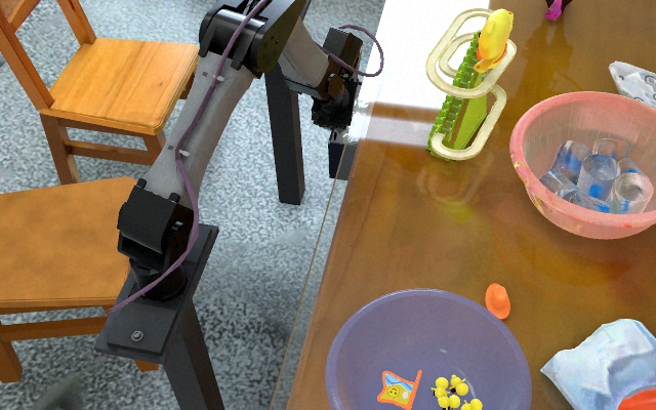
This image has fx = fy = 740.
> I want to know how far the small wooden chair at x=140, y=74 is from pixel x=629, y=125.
About 1053 millimeters.
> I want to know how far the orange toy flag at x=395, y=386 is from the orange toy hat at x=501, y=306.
About 184 millimeters.
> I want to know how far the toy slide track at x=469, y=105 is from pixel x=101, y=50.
About 976 millimeters.
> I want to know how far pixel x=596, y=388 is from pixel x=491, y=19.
About 515 millimeters.
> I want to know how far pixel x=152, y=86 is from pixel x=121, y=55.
About 143 millimeters.
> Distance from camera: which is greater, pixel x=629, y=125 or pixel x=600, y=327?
Pixel x=629, y=125.
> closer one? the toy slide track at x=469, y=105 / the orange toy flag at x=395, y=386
The orange toy flag.
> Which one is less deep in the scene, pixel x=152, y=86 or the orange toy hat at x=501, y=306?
The orange toy hat at x=501, y=306.
